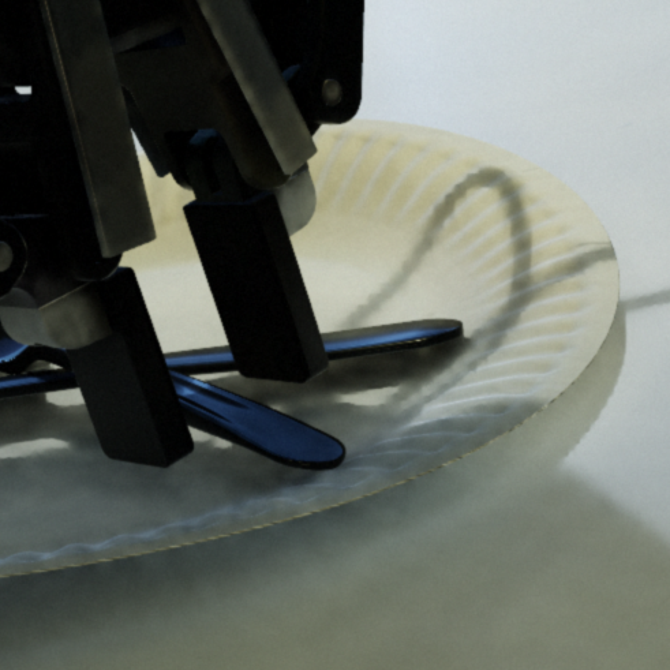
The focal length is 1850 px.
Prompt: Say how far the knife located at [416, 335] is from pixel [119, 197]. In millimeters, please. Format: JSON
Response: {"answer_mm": 88}

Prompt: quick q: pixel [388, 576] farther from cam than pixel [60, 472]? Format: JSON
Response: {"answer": false}

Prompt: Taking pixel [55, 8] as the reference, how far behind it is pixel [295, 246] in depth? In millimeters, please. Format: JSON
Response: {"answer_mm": 155}

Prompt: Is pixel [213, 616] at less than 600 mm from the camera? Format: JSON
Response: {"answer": true}

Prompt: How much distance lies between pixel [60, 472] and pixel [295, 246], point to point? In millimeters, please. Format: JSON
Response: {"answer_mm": 109}

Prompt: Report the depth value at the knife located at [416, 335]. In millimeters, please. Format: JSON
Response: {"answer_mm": 381}

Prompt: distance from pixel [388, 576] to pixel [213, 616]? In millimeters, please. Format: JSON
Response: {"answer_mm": 31}

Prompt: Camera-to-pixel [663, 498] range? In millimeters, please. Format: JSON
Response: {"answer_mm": 319}

